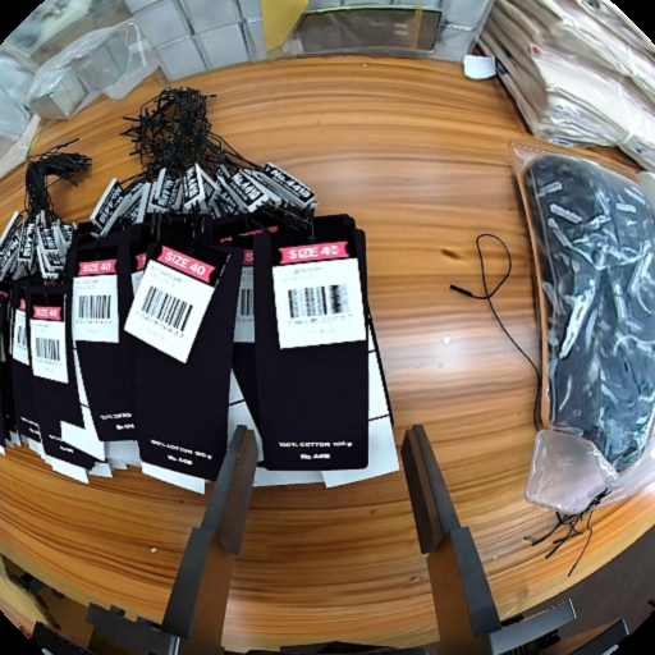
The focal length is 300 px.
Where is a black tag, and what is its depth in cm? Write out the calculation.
Pixel: (314, 333)
Endpoints: (253, 319), (368, 298)
Span in the image = sqrt((368 - 253)**2 + (319 - 298)**2) = 117 px
Real span ~ 5.0 cm
Distance = focal length * real span / span in the image = 300 * 5.0 / 117 = 12.8 cm
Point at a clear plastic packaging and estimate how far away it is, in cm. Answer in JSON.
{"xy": [124, 58], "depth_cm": 14.0}
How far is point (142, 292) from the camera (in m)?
0.116
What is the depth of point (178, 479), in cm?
12.5
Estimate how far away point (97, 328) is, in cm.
12.4
